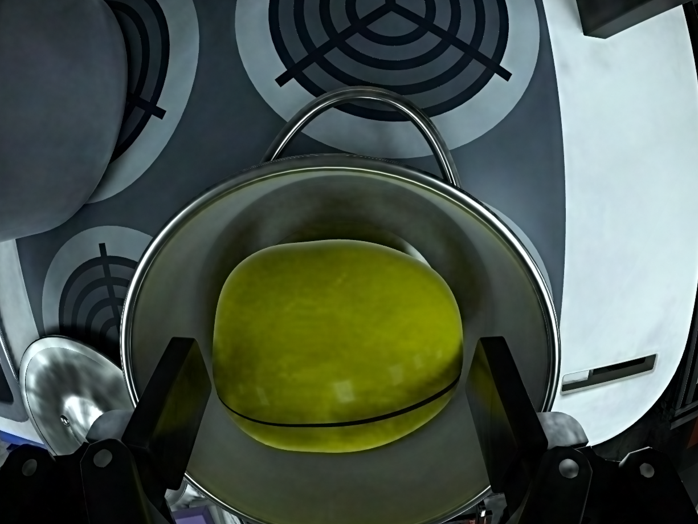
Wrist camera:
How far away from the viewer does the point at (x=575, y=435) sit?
Approximately 67mm.
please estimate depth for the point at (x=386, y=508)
Approximately 113mm.
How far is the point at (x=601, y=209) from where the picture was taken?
I'd say 130mm.
